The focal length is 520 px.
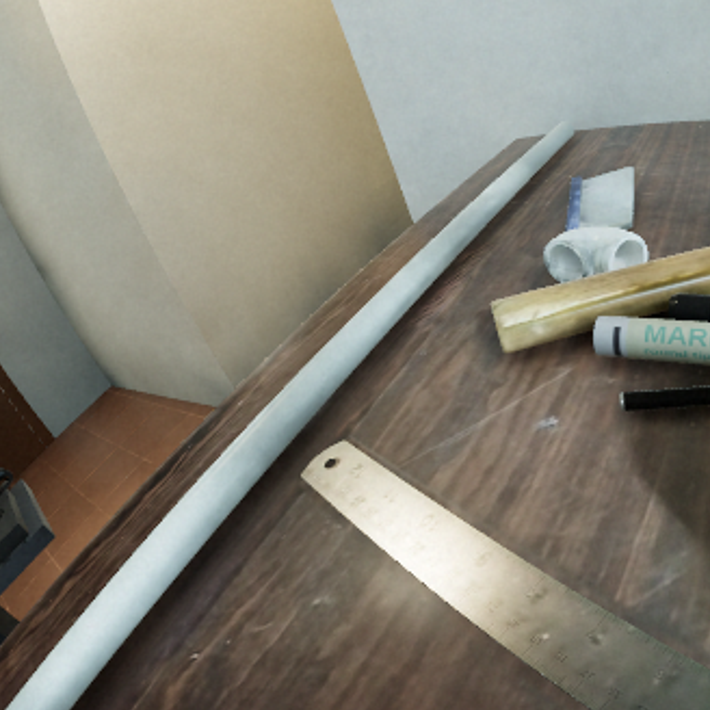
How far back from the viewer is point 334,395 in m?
0.296

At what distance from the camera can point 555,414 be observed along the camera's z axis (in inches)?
8.39

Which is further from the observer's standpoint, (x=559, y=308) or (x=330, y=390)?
(x=330, y=390)

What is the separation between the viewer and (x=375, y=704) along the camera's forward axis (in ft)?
0.456

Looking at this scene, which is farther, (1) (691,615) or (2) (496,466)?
(2) (496,466)

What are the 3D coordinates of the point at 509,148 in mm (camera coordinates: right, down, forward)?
(194, -269, 619)

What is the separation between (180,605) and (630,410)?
210 millimetres

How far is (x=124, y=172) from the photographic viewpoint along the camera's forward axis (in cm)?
139.8

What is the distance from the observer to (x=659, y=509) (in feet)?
0.502

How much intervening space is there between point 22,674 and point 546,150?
612 mm

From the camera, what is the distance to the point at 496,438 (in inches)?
8.53

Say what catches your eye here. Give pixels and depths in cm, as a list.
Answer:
- marker pen (693, 343): 18.9 cm

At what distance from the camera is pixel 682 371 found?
19.9cm

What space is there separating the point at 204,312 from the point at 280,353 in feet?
4.480

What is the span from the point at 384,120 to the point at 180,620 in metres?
0.805

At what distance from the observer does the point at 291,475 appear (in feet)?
0.826

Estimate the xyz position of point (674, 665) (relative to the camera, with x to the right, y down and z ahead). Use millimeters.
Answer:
(86, 86, 107)

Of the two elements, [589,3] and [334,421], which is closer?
[334,421]
